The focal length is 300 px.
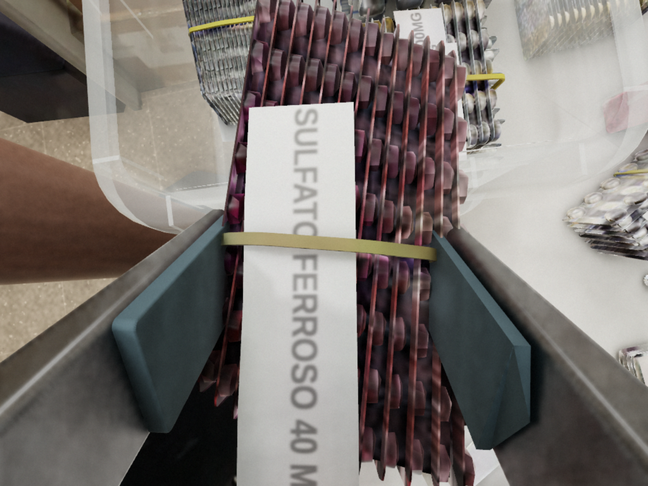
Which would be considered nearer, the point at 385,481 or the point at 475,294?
the point at 475,294

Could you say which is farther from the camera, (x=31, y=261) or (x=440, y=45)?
(x=31, y=261)

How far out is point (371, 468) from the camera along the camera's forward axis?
0.236m

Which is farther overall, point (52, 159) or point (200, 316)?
point (52, 159)

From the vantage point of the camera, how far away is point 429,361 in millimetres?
67

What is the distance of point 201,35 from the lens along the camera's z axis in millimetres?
216

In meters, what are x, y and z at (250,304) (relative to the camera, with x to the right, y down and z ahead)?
(-0.016, 0.013, 0.065)

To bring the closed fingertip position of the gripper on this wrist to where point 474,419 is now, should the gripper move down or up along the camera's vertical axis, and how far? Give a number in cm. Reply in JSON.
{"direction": "down", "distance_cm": 2.4}

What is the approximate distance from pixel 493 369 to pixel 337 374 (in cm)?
3.1

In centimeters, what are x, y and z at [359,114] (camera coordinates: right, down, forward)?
(0.8, -3.0, 7.1)

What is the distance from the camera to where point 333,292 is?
0.209ft

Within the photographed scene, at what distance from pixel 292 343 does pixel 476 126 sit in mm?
160

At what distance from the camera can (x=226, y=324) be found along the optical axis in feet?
0.218

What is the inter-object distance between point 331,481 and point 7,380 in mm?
58

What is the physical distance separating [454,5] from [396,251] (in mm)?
179

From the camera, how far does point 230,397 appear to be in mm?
340

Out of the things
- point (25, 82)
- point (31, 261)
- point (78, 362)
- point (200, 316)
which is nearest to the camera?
point (78, 362)

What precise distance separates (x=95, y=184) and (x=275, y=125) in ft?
1.593

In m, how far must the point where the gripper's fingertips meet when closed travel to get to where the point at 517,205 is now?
0.228

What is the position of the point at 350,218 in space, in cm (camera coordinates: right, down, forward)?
(0.6, -0.5, 6.3)

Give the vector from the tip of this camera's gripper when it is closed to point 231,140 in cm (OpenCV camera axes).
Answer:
(-7.9, -9.0, 17.7)

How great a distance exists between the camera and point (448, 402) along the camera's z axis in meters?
0.064

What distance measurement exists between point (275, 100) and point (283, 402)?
0.067 metres

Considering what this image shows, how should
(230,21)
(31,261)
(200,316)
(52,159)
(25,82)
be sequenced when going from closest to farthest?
(200,316) < (230,21) < (31,261) < (52,159) < (25,82)

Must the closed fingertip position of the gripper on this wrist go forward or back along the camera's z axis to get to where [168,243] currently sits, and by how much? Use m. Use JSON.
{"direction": "back", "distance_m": 0.023}

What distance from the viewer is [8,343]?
1052mm

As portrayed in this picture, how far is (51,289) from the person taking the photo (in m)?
1.057
